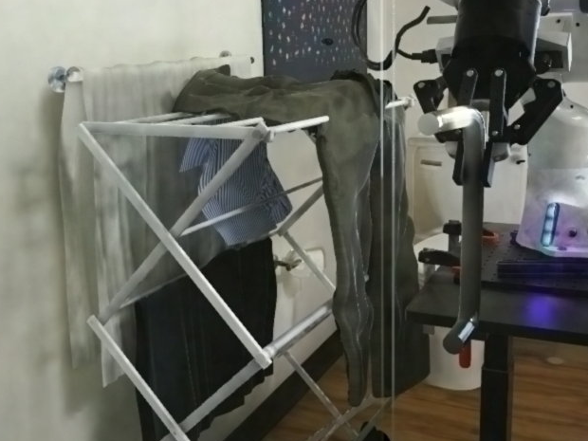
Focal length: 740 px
lens-to-spot at (387, 419) distance	2.33 meters
nearer the camera, the spot at (385, 87) or the spot at (390, 425)	The spot at (385, 87)
spatial distance the spot at (385, 87) to the spot at (387, 419)	1.29 meters
range to the spot at (386, 222)	1.55 meters
est. distance the spot at (388, 353) to the spot at (384, 241)	0.25 meters
the spot at (388, 353) depth from viewpoint	1.60 meters
lens-to-spot at (384, 241) distance	1.54 meters
